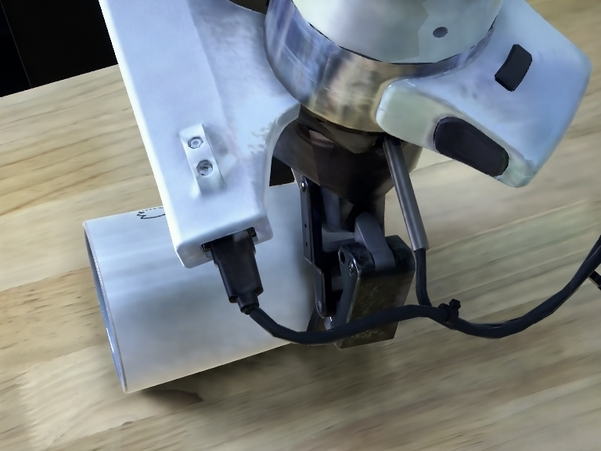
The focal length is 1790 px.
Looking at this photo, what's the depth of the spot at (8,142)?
0.981 metres
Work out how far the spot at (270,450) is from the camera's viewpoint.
0.837 metres
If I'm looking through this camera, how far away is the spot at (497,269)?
0.890 metres
